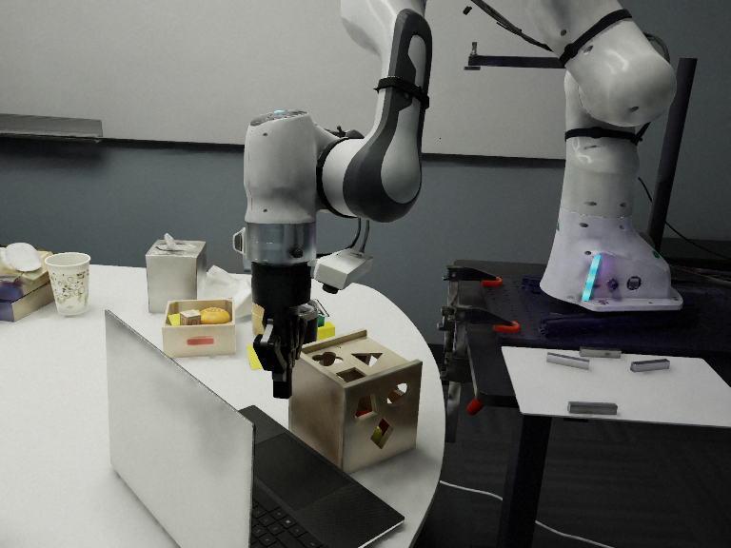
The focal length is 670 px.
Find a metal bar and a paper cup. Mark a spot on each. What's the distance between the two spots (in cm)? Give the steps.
Metal bar: at (609, 406), depth ≈ 82.1 cm
Paper cup: at (64, 271), depth ≈ 135.8 cm
Gap in the image plane ≈ 92.7 cm
Depth gap = 135.8 - 82.1 = 53.7 cm
Distance = √(gap in the image plane² + depth gap²) = √(92.7² + 53.7²) = 107.1 cm
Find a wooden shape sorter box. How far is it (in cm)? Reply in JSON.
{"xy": [332, 395], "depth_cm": 90.8}
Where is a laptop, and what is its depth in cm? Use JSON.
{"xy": [218, 503], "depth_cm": 69.0}
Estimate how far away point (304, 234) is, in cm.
79.7
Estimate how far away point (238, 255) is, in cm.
267.4
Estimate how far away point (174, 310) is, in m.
1.337
